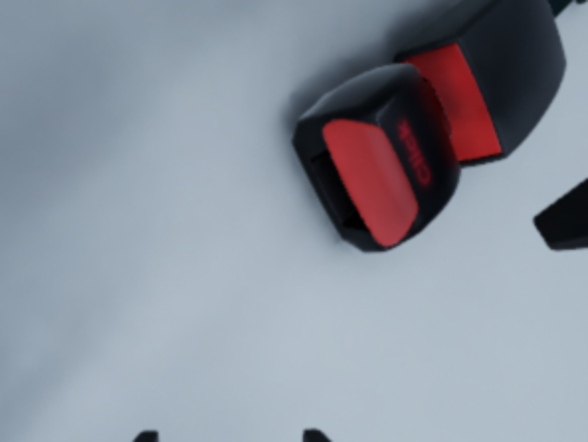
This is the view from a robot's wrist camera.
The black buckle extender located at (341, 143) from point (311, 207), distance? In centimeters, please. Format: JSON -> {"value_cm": 2.9}
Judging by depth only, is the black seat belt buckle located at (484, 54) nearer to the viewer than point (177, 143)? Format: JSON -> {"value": false}
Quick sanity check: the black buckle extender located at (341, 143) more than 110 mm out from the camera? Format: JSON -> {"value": true}
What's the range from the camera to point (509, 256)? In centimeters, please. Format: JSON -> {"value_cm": 28.0}
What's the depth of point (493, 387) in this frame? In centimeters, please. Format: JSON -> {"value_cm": 27.1}
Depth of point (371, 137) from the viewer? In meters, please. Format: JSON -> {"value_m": 0.189}
